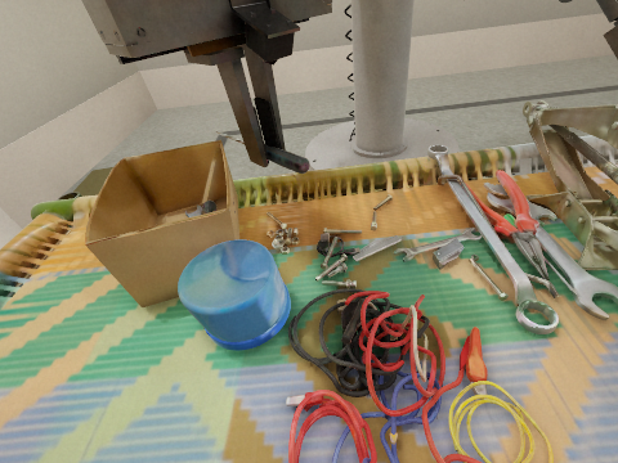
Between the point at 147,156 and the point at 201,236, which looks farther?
the point at 147,156

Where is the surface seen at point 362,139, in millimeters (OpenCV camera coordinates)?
(173, -296, 930)

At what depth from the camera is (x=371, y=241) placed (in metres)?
0.41

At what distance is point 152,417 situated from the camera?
274 millimetres

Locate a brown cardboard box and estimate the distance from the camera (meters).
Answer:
[134,194], 0.439 meters

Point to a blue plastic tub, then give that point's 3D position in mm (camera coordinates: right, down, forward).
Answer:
[250,278], at (-54, 44, 280)

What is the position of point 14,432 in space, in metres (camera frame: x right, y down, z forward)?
(-0.266, 0.183, 0.284)

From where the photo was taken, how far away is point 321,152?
1.01 m

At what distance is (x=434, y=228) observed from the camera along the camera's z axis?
0.41 meters

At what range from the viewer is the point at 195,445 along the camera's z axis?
25.2 cm

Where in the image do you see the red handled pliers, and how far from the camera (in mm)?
[522, 205], 379 mm

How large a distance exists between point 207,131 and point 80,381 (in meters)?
1.99

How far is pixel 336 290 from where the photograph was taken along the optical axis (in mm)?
337

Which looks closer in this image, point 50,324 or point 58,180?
point 50,324

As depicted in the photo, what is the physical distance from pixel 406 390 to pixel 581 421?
0.13 meters

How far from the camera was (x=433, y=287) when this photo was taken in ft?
1.09

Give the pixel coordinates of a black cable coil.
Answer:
[349,364]

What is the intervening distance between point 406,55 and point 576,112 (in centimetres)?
53.3

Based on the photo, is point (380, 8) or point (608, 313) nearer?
point (608, 313)

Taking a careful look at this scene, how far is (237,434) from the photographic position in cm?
25.3

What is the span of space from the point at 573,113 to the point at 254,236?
1.499 ft
